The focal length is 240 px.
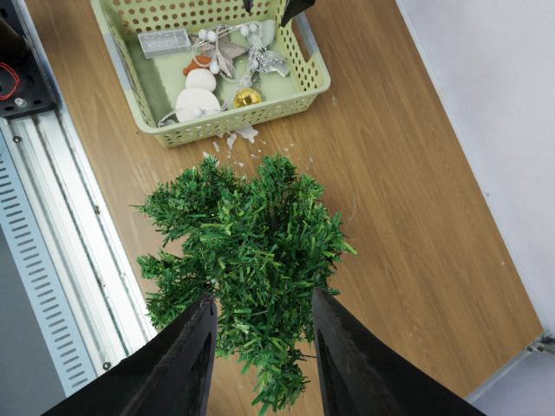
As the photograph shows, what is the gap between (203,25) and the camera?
418 millimetres

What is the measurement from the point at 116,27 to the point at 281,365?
1.630ft

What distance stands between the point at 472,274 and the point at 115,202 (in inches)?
27.34

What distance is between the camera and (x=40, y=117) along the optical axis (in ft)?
1.176

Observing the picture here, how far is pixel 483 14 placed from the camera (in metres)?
0.450

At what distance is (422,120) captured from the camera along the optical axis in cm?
52.5

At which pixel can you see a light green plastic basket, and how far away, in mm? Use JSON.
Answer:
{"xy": [288, 93], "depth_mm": 453}

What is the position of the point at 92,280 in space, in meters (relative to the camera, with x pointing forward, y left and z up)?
(0.347, 0.272, -0.106)

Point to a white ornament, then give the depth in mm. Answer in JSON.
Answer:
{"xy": [203, 93], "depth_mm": 382}

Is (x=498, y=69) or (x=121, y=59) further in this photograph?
(x=498, y=69)

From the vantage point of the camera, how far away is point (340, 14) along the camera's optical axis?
0.509m

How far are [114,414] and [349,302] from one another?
447 mm

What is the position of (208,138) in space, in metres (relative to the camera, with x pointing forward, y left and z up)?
(0.411, 0.120, 0.121)

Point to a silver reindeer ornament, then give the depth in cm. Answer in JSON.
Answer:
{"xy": [259, 59], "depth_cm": 43.1}

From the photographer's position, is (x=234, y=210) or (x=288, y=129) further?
(x=288, y=129)

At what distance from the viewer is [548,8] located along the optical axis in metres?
0.377

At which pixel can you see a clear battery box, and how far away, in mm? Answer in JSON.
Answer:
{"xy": [160, 42], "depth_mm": 392}

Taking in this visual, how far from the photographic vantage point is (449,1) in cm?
49.0

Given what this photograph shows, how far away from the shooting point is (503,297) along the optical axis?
1.691 feet

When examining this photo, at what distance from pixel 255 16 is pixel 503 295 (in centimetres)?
76.8
